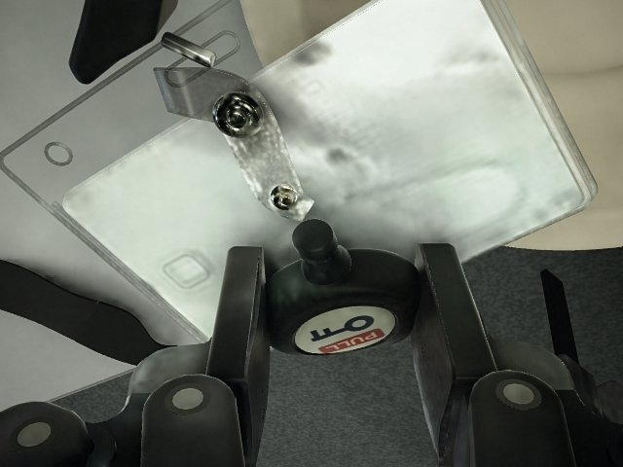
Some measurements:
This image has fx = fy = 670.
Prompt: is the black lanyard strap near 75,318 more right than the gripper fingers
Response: No

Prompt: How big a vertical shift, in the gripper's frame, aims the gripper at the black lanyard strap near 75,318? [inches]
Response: 3.7 inches down

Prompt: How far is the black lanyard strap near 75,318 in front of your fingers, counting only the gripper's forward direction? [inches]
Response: Approximately 4.3 inches

